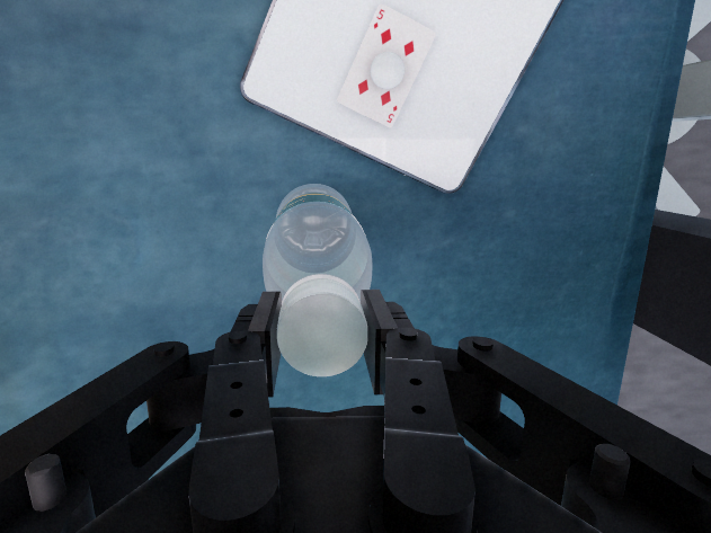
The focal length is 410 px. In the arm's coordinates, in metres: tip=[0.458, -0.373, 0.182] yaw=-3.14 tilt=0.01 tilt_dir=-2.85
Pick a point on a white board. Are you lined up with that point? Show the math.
White board: at (494, 18)
Spot straight below the gripper: (314, 224)
Gap right in the image ≈ 0.156 m
Gap up in the image ≈ 0.167 m
Image right, in the arm's axes = (cos(yaw), sin(yaw)) = (cos(-3.14), sin(-3.14)) = (-1.000, -0.002)
Image up, in the arm's axes = (-sin(yaw), cos(yaw)) = (0.002, -1.000)
Move = gap right · image right + gap up · image up = 0.156 · (-1.000, -0.002) + 0.167 · (0.002, -1.000) = (-0.156, -0.167) m
Goal = tip + move = (0.458, -0.373) + (-0.156, -0.167) = (0.302, -0.540) m
Distance to move = √((-0.156)² + (-0.167)²) = 0.229 m
Lined up (within 0.02 m)? 0.229 ≥ 0.02, so no
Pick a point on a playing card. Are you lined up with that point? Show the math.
Playing card: at (383, 27)
Spot straight below the gripper: (314, 224)
Gap right in the image ≈ 0.061 m
Gap up in the image ≈ 0.159 m
Image right, in the arm's axes = (cos(yaw), sin(yaw)) = (cos(-3.14), sin(-3.14)) = (-1.000, -0.002)
Image up, in the arm's axes = (-sin(yaw), cos(yaw)) = (0.002, -1.000)
Move = gap right · image right + gap up · image up = 0.061 · (-1.000, -0.002) + 0.159 · (0.002, -1.000) = (-0.061, -0.159) m
Goal = tip + move = (0.458, -0.373) + (-0.061, -0.159) = (0.397, -0.532) m
Distance to move = √((-0.061)² + (-0.159)²) = 0.170 m
Lined up (within 0.02 m)? 0.170 ≥ 0.02, so no
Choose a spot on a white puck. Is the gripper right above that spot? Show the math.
White puck: at (387, 77)
Spot straight below the gripper: (314, 224)
Gap right in the image ≈ 0.063 m
Gap up in the image ≈ 0.119 m
Image right, in the arm's axes = (cos(yaw), sin(yaw)) = (cos(-3.14), sin(-3.14)) = (-1.000, -0.002)
Image up, in the arm's axes = (-sin(yaw), cos(yaw)) = (0.002, -1.000)
Move = gap right · image right + gap up · image up = 0.063 · (-1.000, -0.002) + 0.119 · (0.002, -1.000) = (-0.063, -0.119) m
Goal = tip + move = (0.458, -0.373) + (-0.063, -0.119) = (0.395, -0.492) m
Distance to move = √((-0.063)² + (-0.119)²) = 0.135 m
Lined up (within 0.02 m)? 0.135 ≥ 0.02, so no
